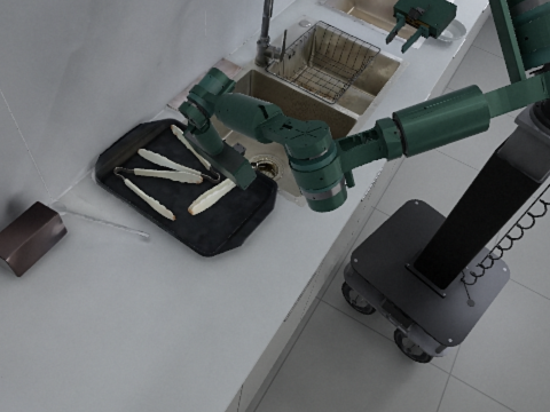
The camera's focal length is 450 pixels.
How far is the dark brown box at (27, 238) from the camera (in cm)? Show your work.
Physical span ≈ 9.2 cm
Opposite edges: (12, 221), (42, 256)
Span in the image = √((42 - 12)² + (256 - 221)²) = 46 px
Distance from the camera = focal length × physical span / span in the image = 450 × 9.2 / 46 = 90.0 cm
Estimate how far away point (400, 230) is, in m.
1.74
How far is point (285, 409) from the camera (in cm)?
167.9
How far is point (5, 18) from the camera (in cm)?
73.7
